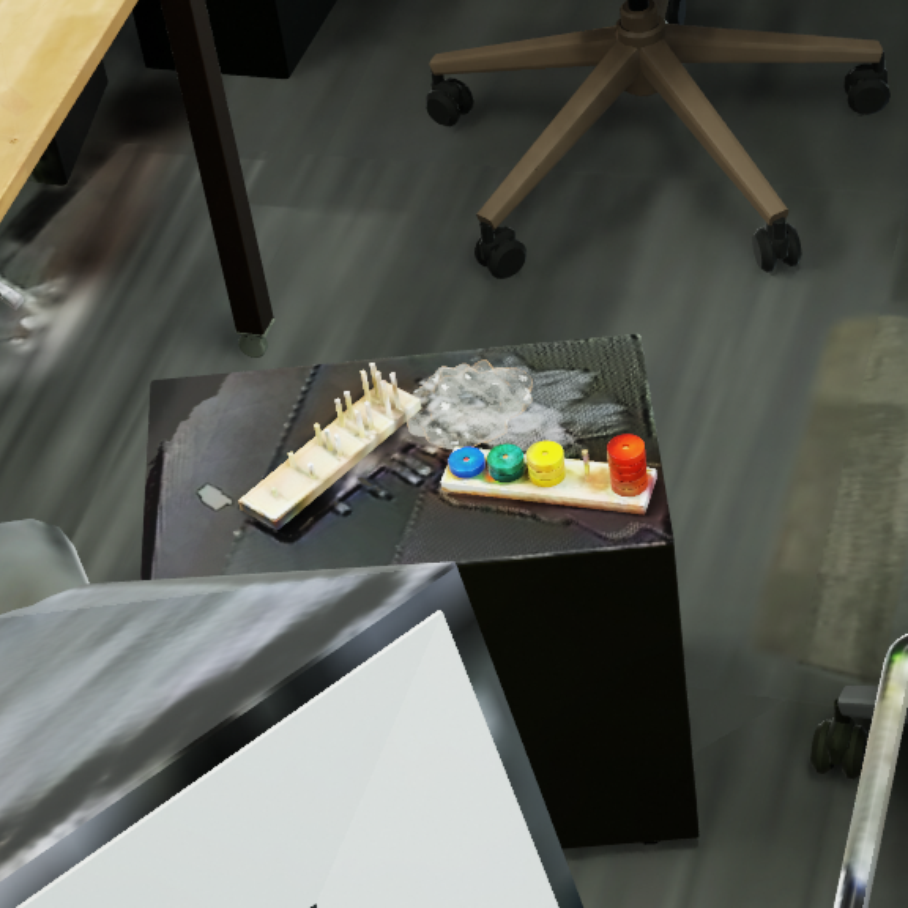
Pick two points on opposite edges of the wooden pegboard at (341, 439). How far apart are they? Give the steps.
Physical span ≈ 20.6 cm
Edge pixels: (263, 523), (397, 382)
Apparent span = √((397 − 263)² + (523 − 382)²) = 195 px
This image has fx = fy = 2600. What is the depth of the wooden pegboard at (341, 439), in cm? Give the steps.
Depth = focal length × physical span / apparent span = 2600 × 20.6 / 195 = 274.7 cm
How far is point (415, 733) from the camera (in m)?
1.04
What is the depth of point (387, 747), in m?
1.03
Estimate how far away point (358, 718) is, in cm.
101.6
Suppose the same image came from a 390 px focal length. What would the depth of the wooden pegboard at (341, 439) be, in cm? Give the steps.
Depth = focal length × physical span / apparent span = 390 × 20.6 / 195 = 41.2 cm
